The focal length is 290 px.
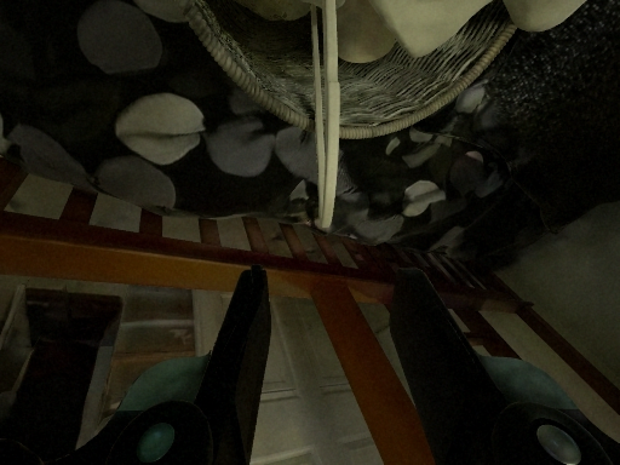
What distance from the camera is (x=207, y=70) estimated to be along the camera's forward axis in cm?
39.7

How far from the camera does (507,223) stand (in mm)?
902

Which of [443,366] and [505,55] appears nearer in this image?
[443,366]

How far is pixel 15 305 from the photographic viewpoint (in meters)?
1.390

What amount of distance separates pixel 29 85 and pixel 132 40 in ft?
0.505

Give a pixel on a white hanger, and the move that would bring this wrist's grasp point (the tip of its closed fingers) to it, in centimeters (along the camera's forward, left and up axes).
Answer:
(331,65), offset (4.1, -0.3, 8.8)

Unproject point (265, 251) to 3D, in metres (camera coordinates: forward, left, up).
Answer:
(0.600, 0.090, -0.038)

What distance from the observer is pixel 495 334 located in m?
0.938

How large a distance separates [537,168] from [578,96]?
168 millimetres

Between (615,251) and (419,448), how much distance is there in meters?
1.158

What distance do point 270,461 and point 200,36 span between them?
126.5 centimetres

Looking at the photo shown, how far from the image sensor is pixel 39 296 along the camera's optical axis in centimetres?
138.6

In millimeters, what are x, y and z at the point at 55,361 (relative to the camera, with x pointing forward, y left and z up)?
(1426, 1233, -624)

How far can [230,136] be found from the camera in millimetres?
446

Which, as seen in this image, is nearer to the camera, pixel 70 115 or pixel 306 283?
pixel 70 115

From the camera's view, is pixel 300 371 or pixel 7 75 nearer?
pixel 7 75

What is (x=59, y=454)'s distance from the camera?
48.33 inches

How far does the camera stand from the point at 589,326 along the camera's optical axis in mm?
1063
